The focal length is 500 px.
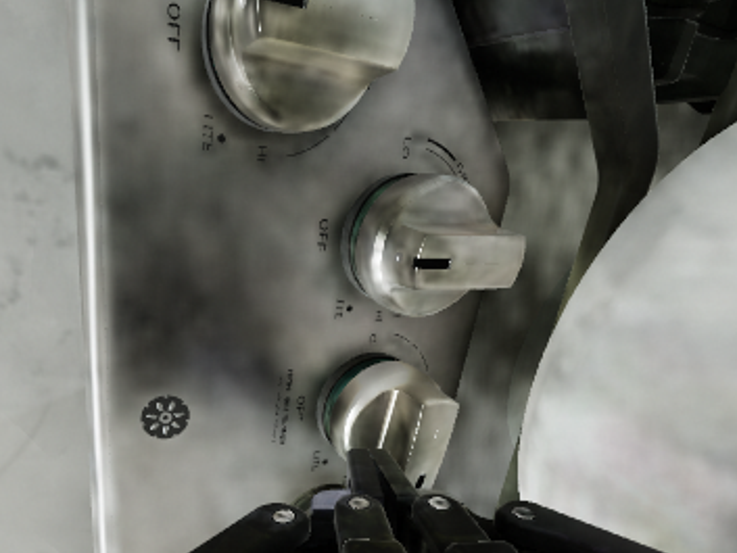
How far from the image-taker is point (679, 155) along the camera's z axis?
0.334 meters

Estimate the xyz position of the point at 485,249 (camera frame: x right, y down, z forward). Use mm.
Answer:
(28, -3, 155)

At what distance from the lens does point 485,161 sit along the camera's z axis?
201 millimetres

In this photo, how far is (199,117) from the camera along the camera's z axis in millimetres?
147

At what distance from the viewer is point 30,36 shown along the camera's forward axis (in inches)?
5.03

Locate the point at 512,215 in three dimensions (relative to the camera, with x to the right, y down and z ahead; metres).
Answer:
(0.059, -0.021, 0.270)

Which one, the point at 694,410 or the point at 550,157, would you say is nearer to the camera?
the point at 694,410

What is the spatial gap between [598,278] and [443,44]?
8.4 centimetres

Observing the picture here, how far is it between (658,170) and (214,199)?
10.17 inches

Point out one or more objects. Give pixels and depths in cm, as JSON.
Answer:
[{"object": "stove knob", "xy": [397, 249], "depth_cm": 15.3}]

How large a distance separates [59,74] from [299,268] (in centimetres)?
8.5

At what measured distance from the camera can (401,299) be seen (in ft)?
0.543

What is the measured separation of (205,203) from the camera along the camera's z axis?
15.1cm

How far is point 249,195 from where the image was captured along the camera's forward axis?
0.157 m

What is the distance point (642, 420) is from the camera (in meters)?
0.144

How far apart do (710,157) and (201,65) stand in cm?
14.1
